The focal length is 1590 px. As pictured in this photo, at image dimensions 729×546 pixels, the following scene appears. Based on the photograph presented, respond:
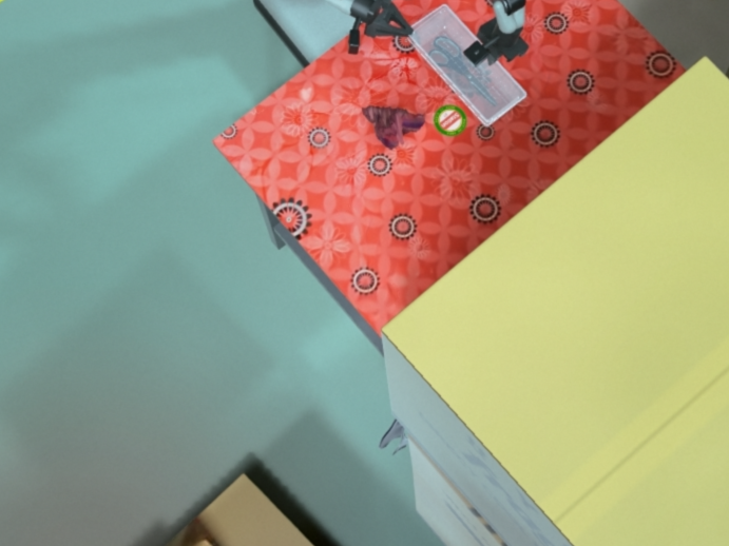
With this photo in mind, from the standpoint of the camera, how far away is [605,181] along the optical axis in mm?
2184

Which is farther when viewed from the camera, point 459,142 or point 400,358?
point 459,142

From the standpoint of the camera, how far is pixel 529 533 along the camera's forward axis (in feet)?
7.625

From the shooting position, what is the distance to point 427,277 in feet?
11.504

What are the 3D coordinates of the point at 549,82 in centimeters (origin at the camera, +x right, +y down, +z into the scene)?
(42.0, -43.3, 362.0)

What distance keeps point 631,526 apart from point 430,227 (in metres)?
1.558

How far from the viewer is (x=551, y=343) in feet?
6.973

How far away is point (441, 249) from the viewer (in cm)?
352.3

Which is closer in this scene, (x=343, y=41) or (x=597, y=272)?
(x=597, y=272)

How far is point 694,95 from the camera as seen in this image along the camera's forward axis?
2.213 m

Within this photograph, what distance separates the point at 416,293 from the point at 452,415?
1.364 m

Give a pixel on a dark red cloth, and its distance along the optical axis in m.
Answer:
(387,128), 3.566 m

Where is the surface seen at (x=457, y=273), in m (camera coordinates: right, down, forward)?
(0.126, 0.001, 2.157)

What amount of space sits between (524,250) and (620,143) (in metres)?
0.204

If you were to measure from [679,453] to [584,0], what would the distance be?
5.960 feet

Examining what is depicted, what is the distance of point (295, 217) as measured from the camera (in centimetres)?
355.7

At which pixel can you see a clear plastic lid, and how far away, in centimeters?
(444,41), 357.1 centimeters

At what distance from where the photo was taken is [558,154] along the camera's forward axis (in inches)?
140.64

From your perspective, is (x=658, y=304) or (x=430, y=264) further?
(x=430, y=264)
